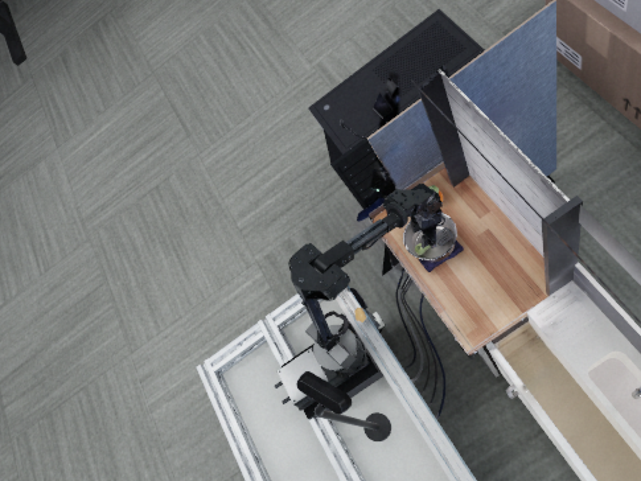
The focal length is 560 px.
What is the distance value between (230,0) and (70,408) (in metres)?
1.943

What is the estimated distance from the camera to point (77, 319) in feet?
7.513

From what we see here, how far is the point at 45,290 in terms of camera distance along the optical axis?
2.417 m

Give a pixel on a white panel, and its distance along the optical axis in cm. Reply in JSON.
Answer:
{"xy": [518, 386], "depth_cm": 117.6}

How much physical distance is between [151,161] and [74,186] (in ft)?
1.405

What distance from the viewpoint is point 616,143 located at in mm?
1730

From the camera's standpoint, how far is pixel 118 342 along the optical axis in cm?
216.8

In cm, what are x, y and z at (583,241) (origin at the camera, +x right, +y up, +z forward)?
(78.6, -0.2, 166.2)

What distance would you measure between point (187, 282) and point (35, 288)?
0.798m

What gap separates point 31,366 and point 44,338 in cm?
12.0

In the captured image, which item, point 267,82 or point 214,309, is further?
point 267,82

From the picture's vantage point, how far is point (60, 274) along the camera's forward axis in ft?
7.938

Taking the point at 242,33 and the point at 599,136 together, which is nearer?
the point at 599,136

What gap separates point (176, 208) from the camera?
230.8 centimetres

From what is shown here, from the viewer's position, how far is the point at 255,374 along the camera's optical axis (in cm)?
137.6

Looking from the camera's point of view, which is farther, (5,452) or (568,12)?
(5,452)

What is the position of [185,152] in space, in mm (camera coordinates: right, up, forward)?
(-584, 381, 2403)

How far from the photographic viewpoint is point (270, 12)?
252.3 cm
